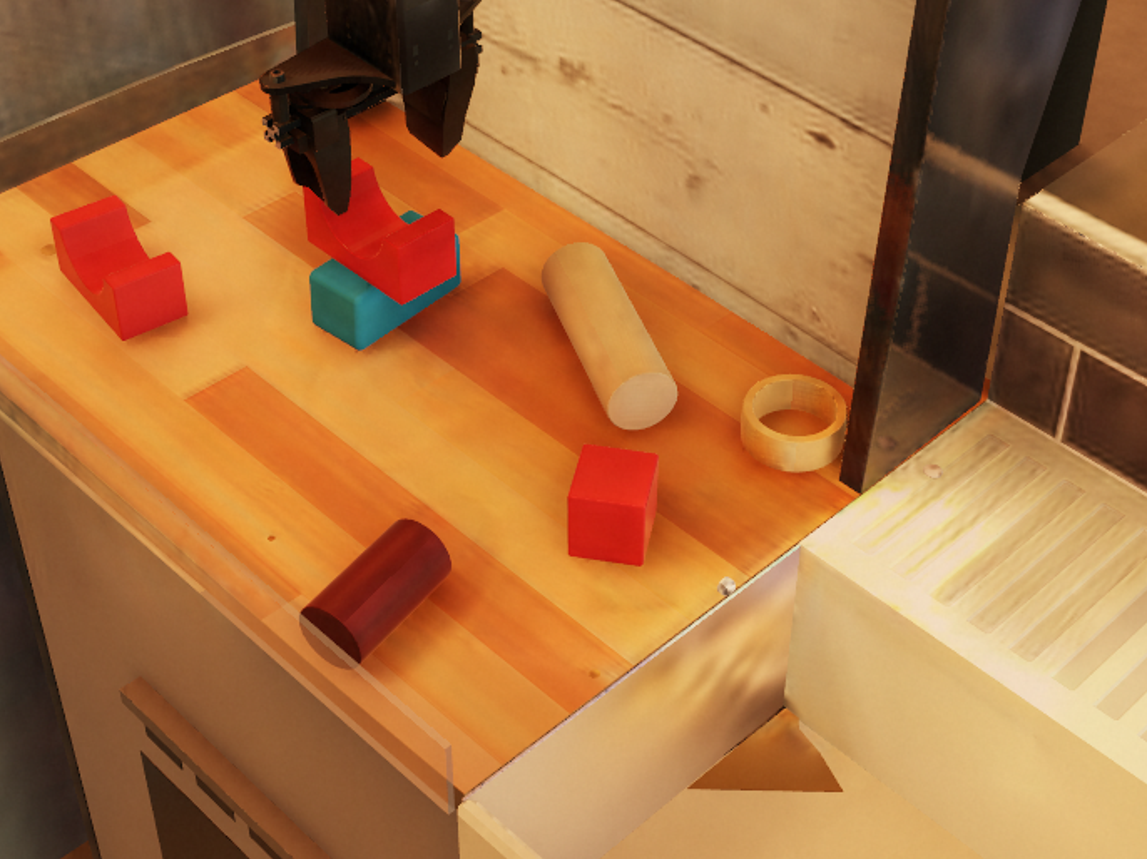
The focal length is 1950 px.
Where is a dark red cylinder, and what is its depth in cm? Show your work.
Pixel: (382, 609)
Edge pixels: (353, 560), (409, 615)
Size in pixels = √((409 - 353)² + (615 - 560)²) = 78 px
True size ≈ 2.7 cm
Depth = focal length × true size / size in pixels = 1950 × 2.7 / 78 = 67.5 cm
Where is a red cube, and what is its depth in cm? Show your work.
Pixel: (617, 478)
Edge pixels: (603, 561), (619, 447)
Size in pixels = √((619 - 603)² + (561 - 447)²) = 115 px
True size ≈ 4.2 cm
Depth = focal length × true size / size in pixels = 1950 × 4.2 / 115 = 71.2 cm
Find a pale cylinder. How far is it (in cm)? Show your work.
Pixel: (594, 316)
Edge pixels: (575, 352), (640, 319)
Size in pixels = √((640 - 575)² + (352 - 319)²) = 73 px
True size ≈ 2.9 cm
Depth = focal length × true size / size in pixels = 1950 × 2.9 / 73 = 77.5 cm
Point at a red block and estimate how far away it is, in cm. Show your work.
Pixel: (96, 241)
Edge pixels: (71, 210), (169, 322)
Size in pixels = √((169 - 71)² + (322 - 210)²) = 149 px
True size ≈ 6.5 cm
Depth = focal length × true size / size in pixels = 1950 × 6.5 / 149 = 85.1 cm
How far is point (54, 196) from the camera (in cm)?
87.5
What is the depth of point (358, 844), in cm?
76.2
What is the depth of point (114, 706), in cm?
90.8
